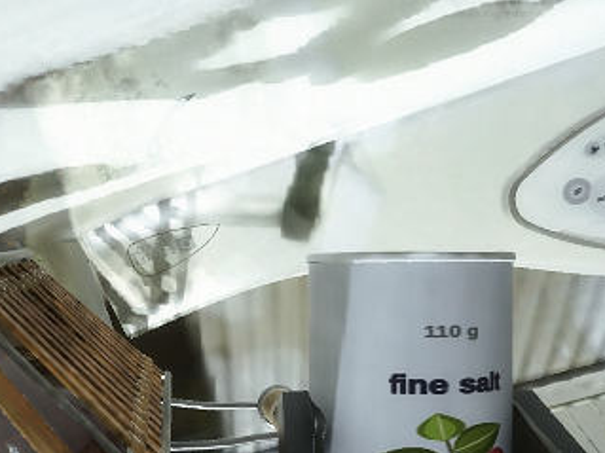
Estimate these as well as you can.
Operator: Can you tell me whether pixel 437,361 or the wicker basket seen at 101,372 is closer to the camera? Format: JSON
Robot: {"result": "pixel 437,361"}
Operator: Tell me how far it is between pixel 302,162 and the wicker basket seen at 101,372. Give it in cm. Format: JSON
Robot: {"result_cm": 19}
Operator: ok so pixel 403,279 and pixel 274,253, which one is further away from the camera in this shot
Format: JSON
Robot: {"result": "pixel 274,253"}
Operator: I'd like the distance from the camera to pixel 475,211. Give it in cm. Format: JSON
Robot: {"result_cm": 51}
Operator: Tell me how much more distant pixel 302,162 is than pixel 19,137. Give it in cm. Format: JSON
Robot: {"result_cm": 36}
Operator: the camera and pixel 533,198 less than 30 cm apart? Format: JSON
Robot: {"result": false}
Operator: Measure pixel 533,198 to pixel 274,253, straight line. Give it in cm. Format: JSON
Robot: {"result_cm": 16}
